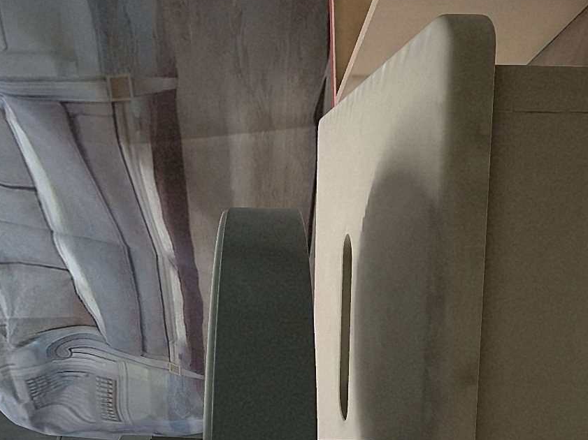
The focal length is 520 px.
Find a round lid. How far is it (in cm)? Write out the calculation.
Pixel: (279, 414)
Opposite edges: (206, 355), (315, 355)
Span in pixels = 315 − 206 = 109 px
True span ≈ 1.6 cm
Distance = focal length × true span / span in pixels = 520 × 1.6 / 109 = 7.6 cm
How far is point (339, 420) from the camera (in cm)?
17.5
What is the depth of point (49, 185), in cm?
73.1
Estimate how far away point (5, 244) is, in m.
0.85
